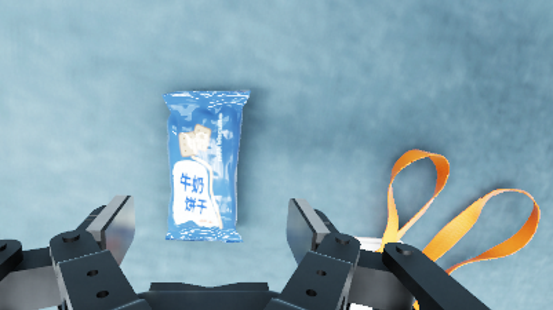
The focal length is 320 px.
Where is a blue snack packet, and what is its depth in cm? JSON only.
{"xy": [210, 175], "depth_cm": 21.6}
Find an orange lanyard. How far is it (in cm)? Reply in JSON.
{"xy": [432, 251], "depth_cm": 27.7}
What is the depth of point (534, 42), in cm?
24.3
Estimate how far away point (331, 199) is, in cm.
26.4
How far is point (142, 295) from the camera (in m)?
0.077
